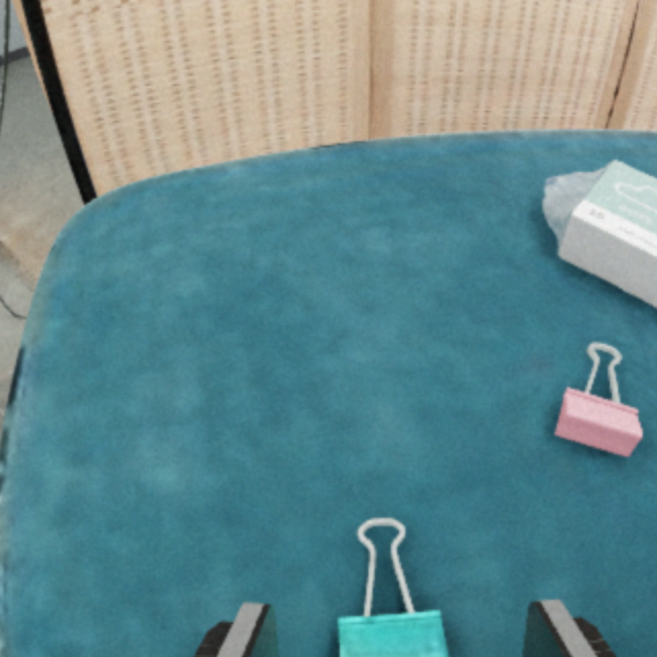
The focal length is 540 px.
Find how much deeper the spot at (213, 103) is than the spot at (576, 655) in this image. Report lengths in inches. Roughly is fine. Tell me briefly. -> Estimated 26 inches.
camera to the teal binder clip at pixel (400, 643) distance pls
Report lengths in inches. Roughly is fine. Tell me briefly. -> Somewhere near 5 inches.
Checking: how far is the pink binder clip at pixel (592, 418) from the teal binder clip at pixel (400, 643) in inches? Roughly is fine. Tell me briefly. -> Around 4 inches, point to point.
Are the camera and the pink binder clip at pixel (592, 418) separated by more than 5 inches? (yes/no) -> Yes
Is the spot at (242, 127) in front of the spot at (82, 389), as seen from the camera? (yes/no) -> No
